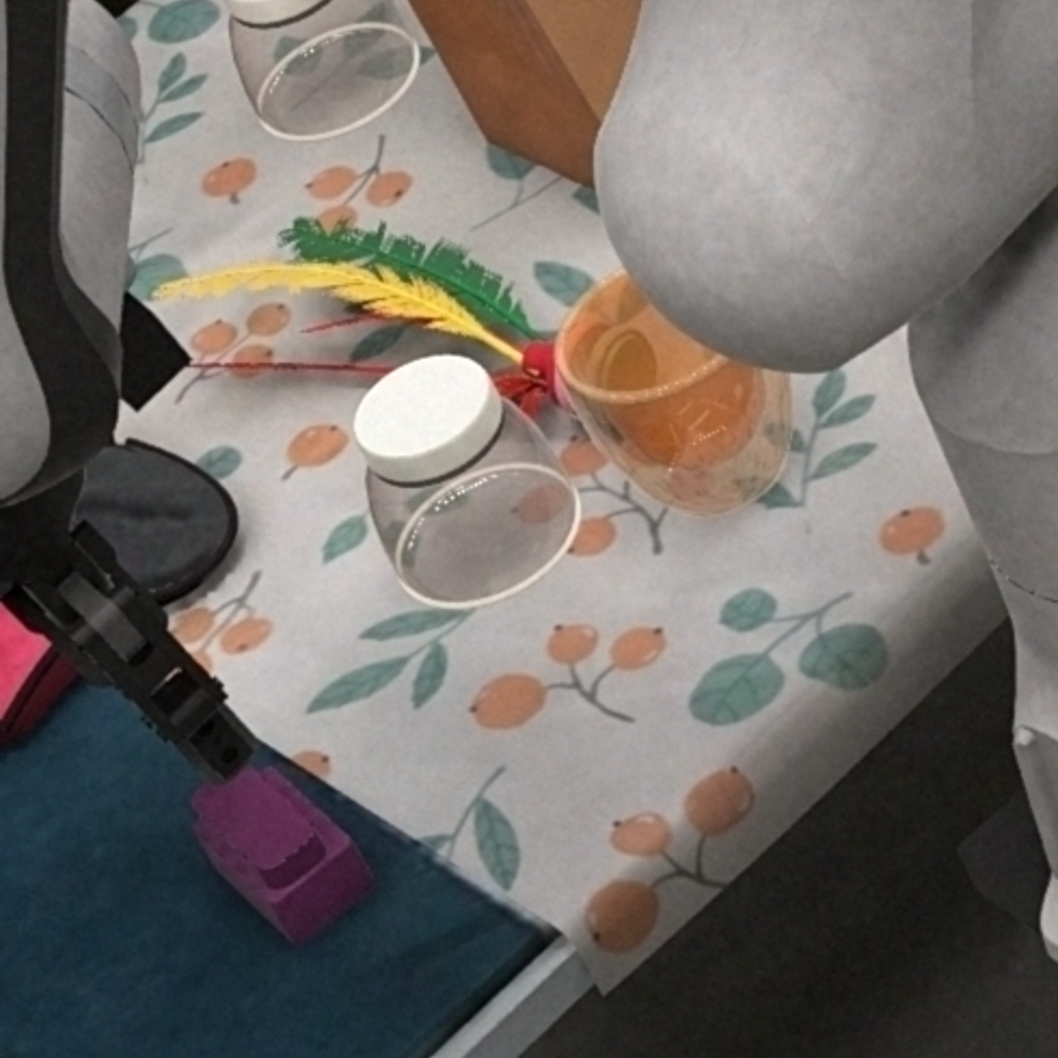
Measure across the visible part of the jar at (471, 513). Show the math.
True size ≈ 7.3 cm
Edges: (389, 557), (563, 466)
Size in pixels = √((563 − 389)² + (557 − 466)²) = 196 px
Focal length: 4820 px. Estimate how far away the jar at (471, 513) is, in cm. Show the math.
Distance from the camera = focal length × true size ÷ size in pixels = 4820 × 7.3 ÷ 196 = 179.5 cm
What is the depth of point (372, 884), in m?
1.70
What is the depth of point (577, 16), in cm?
187.2
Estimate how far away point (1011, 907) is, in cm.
158.8
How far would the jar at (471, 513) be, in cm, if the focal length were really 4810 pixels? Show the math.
Distance from the camera = focal length × true size ÷ size in pixels = 4810 × 7.3 ÷ 196 = 179.1 cm
